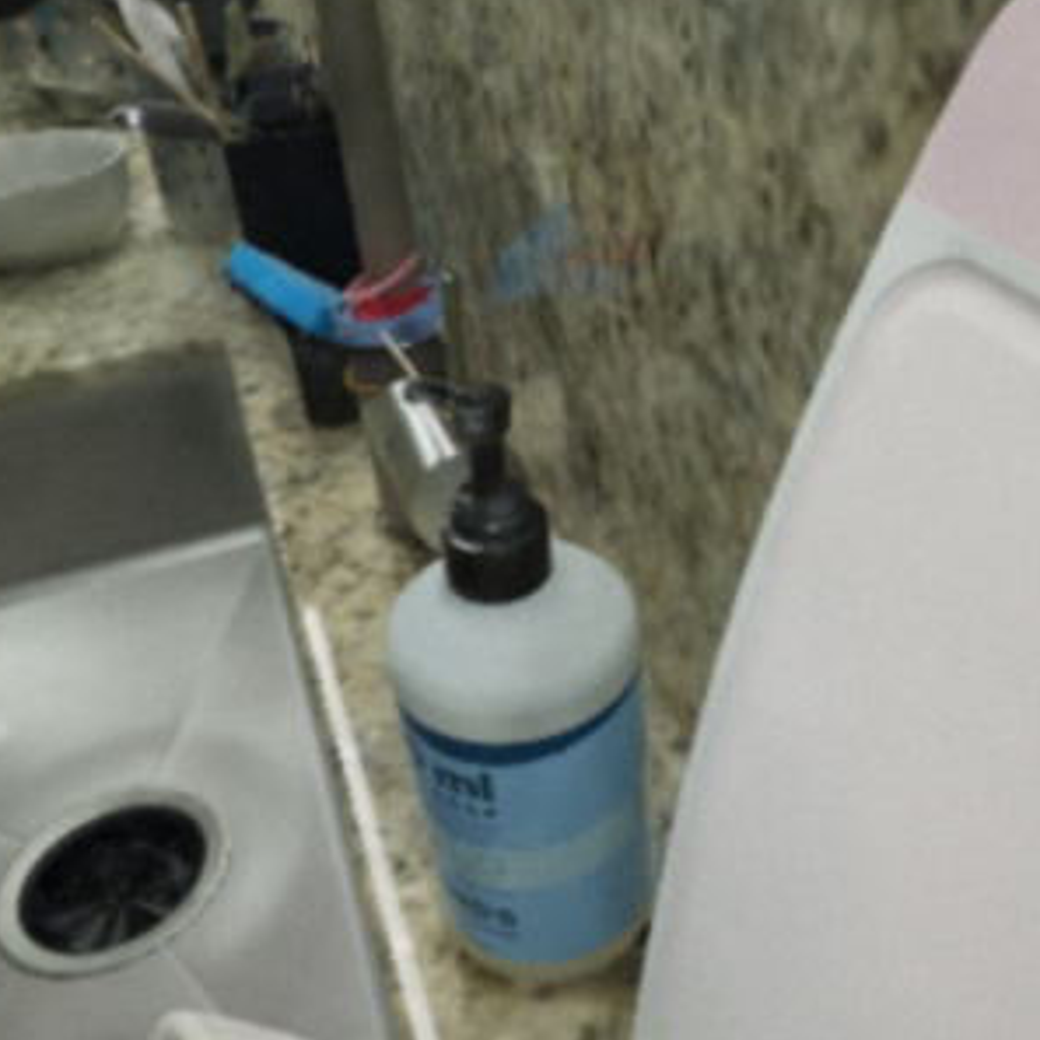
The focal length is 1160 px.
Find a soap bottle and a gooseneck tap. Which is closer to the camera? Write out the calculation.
Soap bottle: pixel (520, 856), depth ≈ 30.1 cm
Gooseneck tap: pixel (358, 22), depth ≈ 42.1 cm
Compare the depths: 30.1 < 42.1
Closer: soap bottle
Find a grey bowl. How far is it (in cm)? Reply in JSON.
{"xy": [54, 208], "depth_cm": 81.1}
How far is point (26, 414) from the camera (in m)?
0.71
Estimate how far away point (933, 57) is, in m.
0.19
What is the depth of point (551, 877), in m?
0.31
